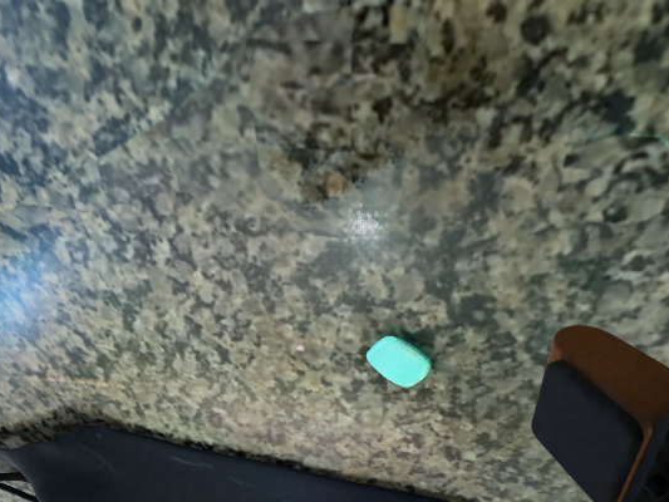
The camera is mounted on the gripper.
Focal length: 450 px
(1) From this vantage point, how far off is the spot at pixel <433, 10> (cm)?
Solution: 14.6 cm
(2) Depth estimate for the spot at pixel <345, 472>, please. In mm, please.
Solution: 287 mm
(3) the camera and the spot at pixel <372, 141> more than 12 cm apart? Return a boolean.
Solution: true
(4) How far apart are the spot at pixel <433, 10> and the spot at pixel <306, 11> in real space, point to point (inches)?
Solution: 1.7 in
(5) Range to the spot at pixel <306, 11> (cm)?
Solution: 15.6 cm
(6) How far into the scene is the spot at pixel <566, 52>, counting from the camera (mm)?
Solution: 143 mm
